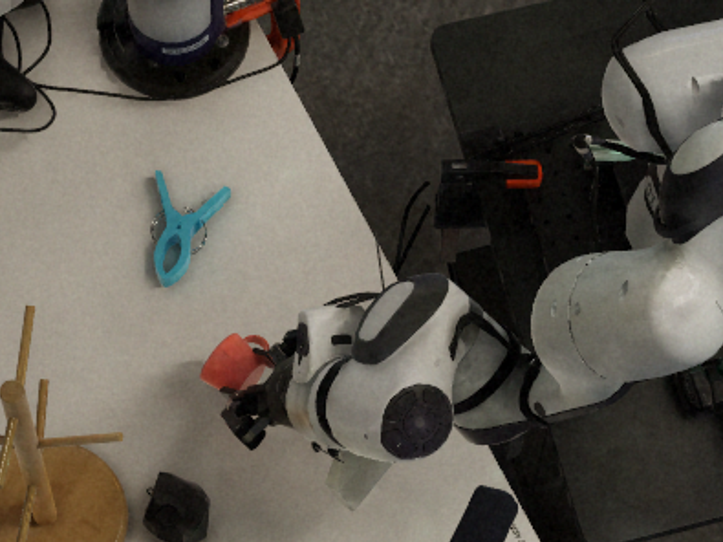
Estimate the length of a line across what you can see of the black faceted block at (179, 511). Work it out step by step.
Physical size ≈ 6.1 cm
Opposite edges: (146, 507), (208, 516)
Apparent size = sqrt((208 - 146)^2 + (516 - 507)^2) = 63 px
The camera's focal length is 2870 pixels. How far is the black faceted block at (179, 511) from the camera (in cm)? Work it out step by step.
Distance = focal length * physical size / apparent size = 2870 * 6.1 / 63 = 277.9 cm
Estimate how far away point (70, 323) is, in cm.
293.1
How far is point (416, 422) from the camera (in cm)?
253.5
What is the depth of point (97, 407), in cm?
290.2
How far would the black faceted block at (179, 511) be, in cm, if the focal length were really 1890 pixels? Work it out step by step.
Distance = focal length * physical size / apparent size = 1890 * 6.1 / 63 = 183.0 cm
